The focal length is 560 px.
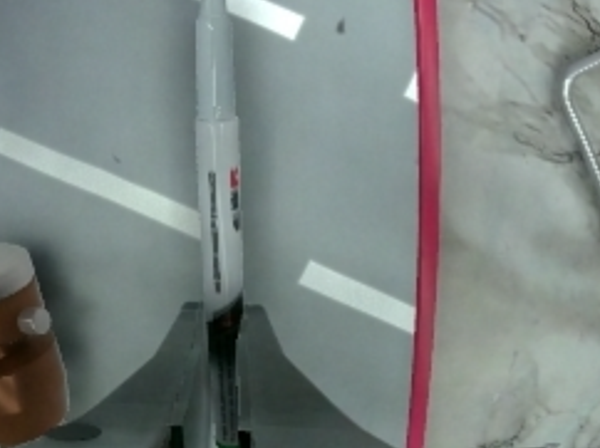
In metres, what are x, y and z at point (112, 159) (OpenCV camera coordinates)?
(-0.050, -0.018, 0.143)

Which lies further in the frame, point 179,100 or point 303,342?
point 303,342

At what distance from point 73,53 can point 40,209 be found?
45 mm

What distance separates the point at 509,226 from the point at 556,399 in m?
0.070

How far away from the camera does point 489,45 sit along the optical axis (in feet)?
0.466

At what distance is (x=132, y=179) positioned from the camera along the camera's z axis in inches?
5.70

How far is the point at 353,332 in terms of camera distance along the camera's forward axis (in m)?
0.160

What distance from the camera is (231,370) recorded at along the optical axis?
14.1 cm

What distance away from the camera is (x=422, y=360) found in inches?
6.35

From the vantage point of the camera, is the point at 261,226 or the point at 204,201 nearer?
the point at 204,201

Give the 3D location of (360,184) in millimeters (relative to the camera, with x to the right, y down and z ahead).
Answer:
(16, -11, 147)

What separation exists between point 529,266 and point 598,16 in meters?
0.079

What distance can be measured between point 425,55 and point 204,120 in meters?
0.059

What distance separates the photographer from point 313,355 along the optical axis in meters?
0.162

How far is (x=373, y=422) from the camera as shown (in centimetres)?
16.9

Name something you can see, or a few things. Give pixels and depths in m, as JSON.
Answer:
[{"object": "copper-colored hardware", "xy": [6, 367], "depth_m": 0.127}]

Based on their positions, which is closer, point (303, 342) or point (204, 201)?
point (204, 201)

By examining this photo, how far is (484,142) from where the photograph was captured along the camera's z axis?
150mm
